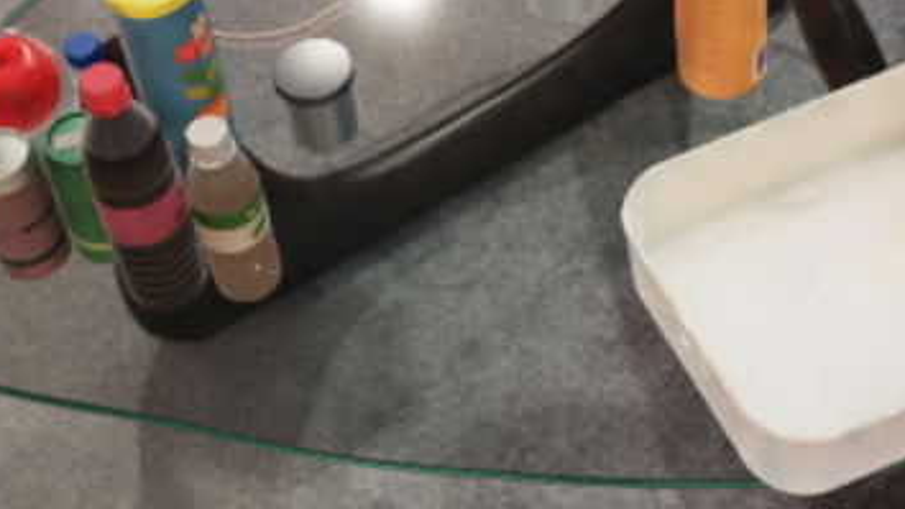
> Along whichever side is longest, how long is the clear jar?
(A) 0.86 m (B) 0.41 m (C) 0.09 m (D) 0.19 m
(C)
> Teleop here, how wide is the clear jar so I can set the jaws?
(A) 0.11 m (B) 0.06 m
(B)
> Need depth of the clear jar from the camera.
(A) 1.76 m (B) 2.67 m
(A)
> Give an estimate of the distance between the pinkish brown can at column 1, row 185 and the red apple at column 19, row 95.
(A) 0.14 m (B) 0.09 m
(A)
